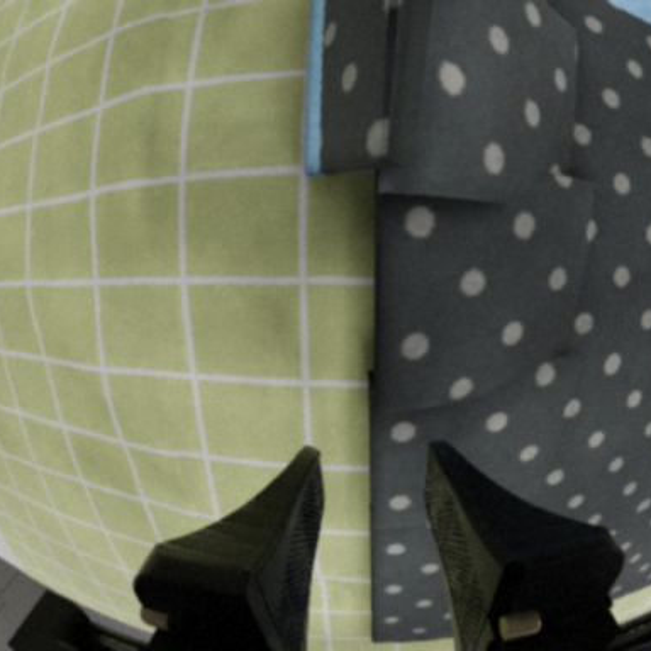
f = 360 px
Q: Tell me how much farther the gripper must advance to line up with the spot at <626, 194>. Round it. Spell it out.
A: Two centimetres.
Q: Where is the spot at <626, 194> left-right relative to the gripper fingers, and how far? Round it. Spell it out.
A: Ten centimetres to the right.
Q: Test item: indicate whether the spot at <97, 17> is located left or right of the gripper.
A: Left.
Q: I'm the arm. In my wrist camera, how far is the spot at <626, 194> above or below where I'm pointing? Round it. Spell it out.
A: Ten centimetres up.
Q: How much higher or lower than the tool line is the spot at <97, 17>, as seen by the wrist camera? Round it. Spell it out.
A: Nineteen centimetres up.
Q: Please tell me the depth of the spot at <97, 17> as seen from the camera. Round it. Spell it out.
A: Nine centimetres.
